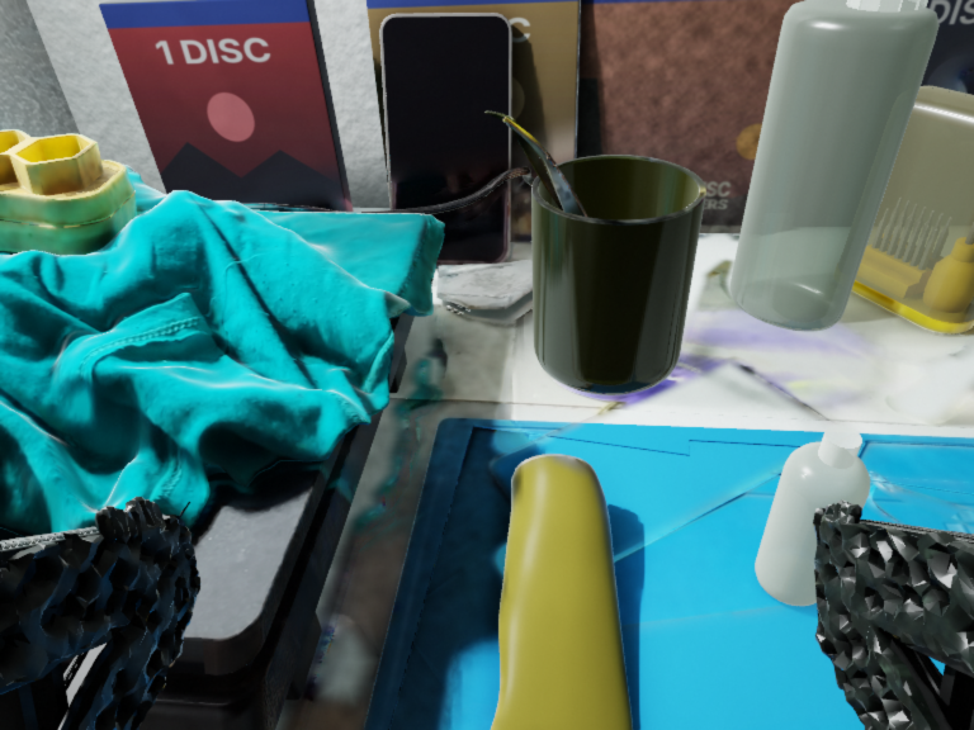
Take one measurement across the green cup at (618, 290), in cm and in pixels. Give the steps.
Physical size ≈ 12.6 cm
Opposite edges: (618, 154), (618, 395)
Size in pixels = 395 - 154 = 241 px
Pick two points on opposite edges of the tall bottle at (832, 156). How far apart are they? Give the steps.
Physical size ≈ 6.6 cm
Opposite edges: (761, 134), (890, 175)
Size in pixels = √((890 - 761)² + (175 - 134)²) = 135 px
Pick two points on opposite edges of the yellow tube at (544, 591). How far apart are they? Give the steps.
Physical size ≈ 4.3 cm
Opposite edges: (502, 591), (617, 591)
Size in pixels = 617 - 502 = 115 px
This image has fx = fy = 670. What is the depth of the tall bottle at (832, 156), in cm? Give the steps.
Distance from the camera = focal length · physical size / size in pixels = 670 · 6.6 / 135 = 32.8 cm
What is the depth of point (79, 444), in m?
0.220
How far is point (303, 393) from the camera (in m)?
0.225
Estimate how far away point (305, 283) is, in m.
0.254
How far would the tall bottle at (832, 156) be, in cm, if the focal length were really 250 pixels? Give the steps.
Distance from the camera = focal length · physical size / size in pixels = 250 · 6.6 / 135 = 12.2 cm
